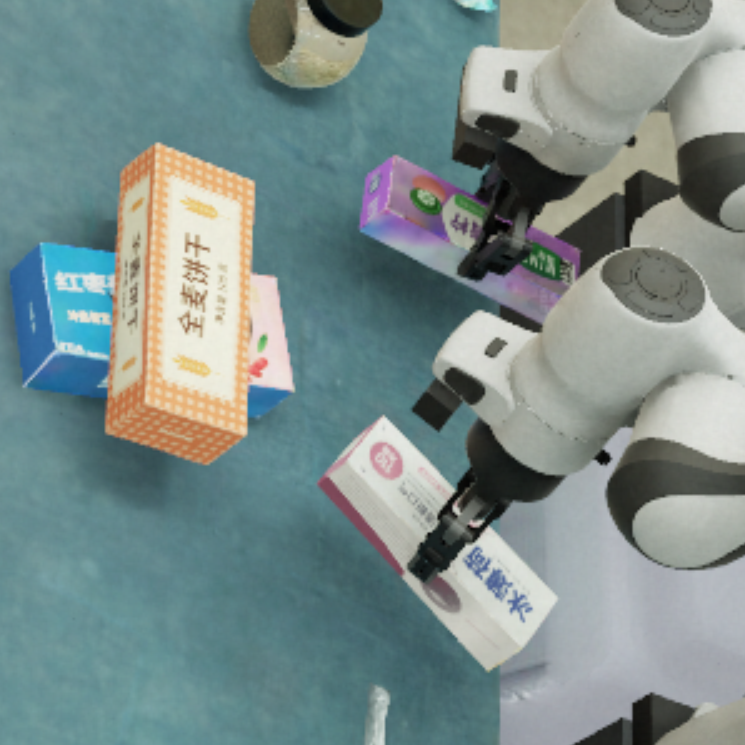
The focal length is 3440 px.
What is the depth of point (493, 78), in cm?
256.7
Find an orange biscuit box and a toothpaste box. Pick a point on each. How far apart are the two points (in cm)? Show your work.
Orange biscuit box: pixel (211, 216), depth ≈ 254.7 cm
Toothpaste box: pixel (473, 606), depth ≈ 251.0 cm
Offset across the image ≈ 34.4 cm
Depth offset = 254.7 - 251.0 = 3.7 cm
Total distance = √(offset across the image² + depth offset²) = √(34.4² + 3.7²) = 34.6 cm
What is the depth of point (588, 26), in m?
2.486
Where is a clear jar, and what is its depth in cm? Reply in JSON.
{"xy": [291, 33], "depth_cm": 275.0}
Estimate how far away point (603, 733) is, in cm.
270.2
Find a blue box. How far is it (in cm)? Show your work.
Pixel: (53, 333)
Opposite edges: (55, 392), (64, 245)
Size in the image = √((64 - 55)² + (392 - 245)²) = 147 px
Physical size ≈ 10.7 cm
Depth = focal length · physical size / size in the image = 3440 · 10.7 / 147 = 250.4 cm
